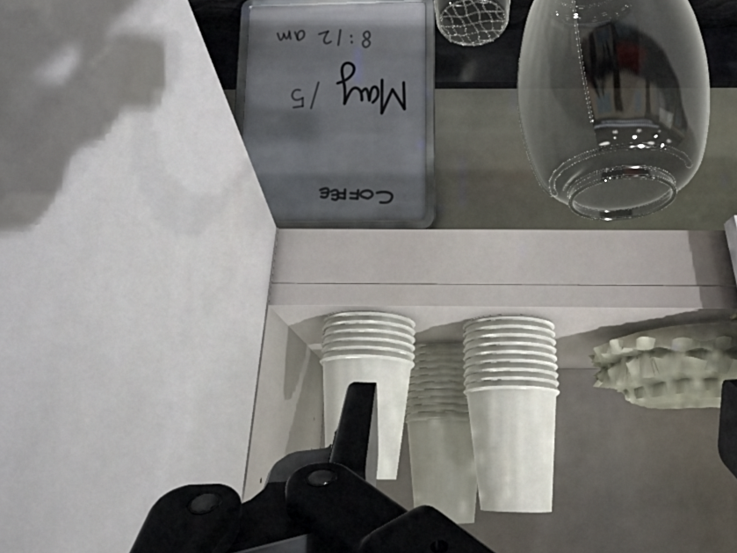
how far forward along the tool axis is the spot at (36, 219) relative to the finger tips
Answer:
12 millimeters
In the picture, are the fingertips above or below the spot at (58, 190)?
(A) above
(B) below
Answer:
B
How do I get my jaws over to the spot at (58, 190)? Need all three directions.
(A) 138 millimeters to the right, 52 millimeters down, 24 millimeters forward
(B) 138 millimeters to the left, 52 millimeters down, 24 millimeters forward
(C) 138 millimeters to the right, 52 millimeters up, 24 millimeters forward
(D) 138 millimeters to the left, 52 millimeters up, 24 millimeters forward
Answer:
D
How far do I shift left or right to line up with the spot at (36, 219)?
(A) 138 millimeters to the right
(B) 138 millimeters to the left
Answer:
B
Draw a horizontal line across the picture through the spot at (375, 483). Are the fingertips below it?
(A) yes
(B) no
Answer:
B
